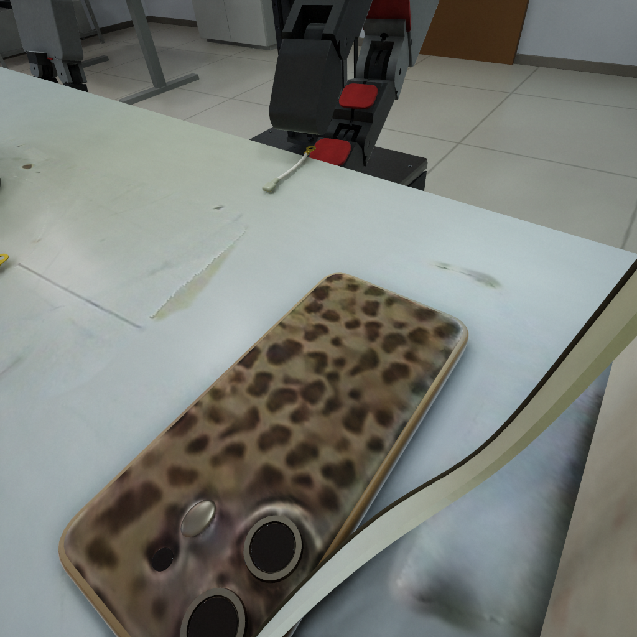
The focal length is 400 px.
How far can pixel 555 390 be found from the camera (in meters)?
0.077

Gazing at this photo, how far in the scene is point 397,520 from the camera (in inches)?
4.07

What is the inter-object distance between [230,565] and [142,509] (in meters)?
0.034

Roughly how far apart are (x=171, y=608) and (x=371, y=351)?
0.338ft

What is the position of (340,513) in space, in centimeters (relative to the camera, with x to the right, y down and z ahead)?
(0.7, 5.8, 12.0)

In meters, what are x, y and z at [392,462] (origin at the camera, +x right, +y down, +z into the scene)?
(0.024, 0.047, 0.131)

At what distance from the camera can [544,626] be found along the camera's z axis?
90 mm

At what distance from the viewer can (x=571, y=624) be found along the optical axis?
7.9 centimetres

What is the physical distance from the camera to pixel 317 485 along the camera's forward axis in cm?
12.6

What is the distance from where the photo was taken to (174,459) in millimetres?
135

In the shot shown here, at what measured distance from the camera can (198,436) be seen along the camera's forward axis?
0.141 m

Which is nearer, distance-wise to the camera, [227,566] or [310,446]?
[227,566]

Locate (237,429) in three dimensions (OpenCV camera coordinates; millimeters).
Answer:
(-28, 39, 142)

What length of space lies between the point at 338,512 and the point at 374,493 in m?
0.013

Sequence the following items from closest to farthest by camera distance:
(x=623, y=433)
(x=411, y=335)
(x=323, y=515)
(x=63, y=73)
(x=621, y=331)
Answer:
(x=621, y=331) < (x=623, y=433) < (x=323, y=515) < (x=411, y=335) < (x=63, y=73)

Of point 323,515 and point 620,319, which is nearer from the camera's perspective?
point 620,319

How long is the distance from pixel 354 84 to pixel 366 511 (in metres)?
0.384

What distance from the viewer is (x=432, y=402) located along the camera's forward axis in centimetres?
15.1

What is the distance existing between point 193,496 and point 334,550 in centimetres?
4.7

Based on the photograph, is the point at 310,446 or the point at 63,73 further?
the point at 63,73

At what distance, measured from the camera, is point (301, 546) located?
0.113 metres

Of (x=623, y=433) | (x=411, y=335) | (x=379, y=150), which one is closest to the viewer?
(x=623, y=433)
